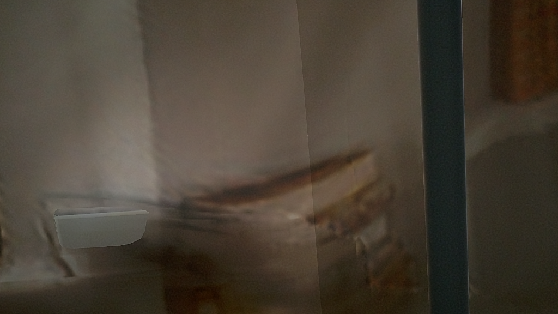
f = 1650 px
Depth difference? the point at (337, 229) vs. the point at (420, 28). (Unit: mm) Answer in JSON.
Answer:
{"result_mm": 220}
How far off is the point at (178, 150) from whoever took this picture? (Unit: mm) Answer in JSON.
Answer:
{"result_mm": 994}
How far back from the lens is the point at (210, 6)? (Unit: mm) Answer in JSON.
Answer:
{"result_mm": 952}
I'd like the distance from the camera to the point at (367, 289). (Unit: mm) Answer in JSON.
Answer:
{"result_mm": 1056}
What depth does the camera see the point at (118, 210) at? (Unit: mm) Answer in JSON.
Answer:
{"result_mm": 1017}
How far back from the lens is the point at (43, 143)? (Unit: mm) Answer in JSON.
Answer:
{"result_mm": 1001}
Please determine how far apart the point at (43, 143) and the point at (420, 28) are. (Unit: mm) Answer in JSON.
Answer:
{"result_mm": 297}
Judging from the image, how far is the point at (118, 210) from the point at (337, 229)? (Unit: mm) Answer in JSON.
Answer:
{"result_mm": 135}
